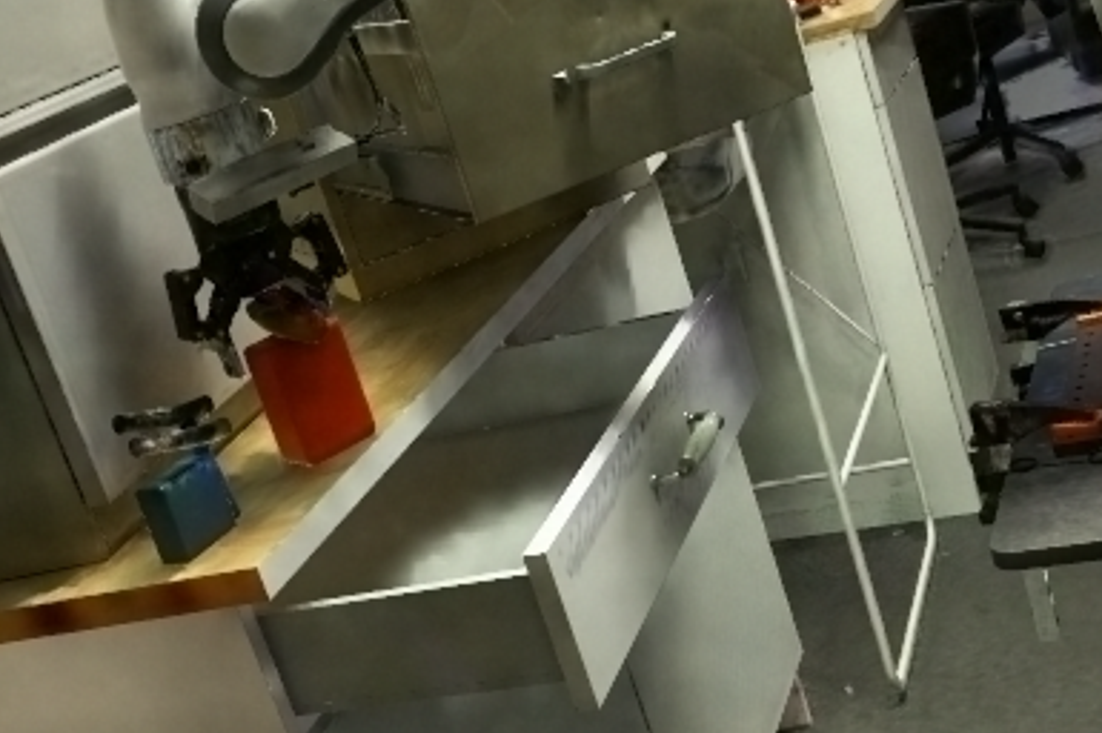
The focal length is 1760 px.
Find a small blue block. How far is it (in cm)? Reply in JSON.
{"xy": [181, 493], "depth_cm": 132.4}
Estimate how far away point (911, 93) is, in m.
3.10
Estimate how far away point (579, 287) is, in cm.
203.4
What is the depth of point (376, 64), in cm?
167.2
